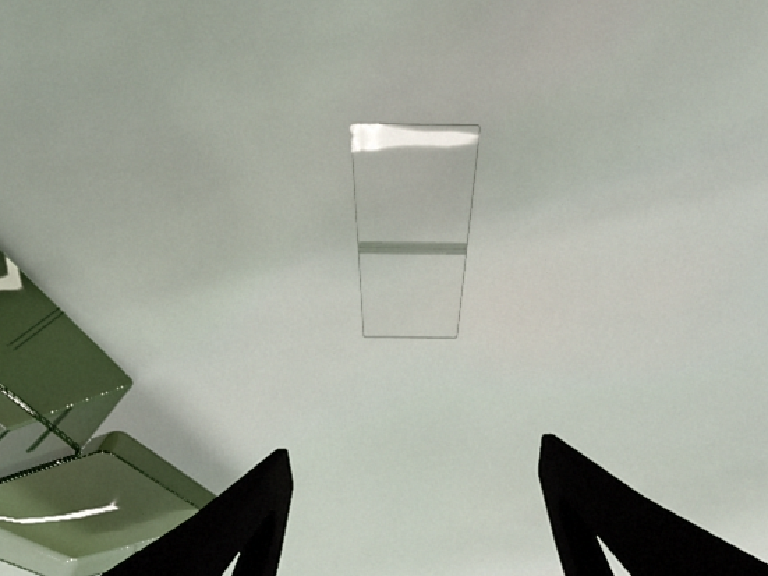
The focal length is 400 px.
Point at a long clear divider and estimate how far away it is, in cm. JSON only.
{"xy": [416, 232], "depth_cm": 17.9}
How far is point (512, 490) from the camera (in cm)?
28.6
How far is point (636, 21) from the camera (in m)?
0.143
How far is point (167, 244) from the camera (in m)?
0.189
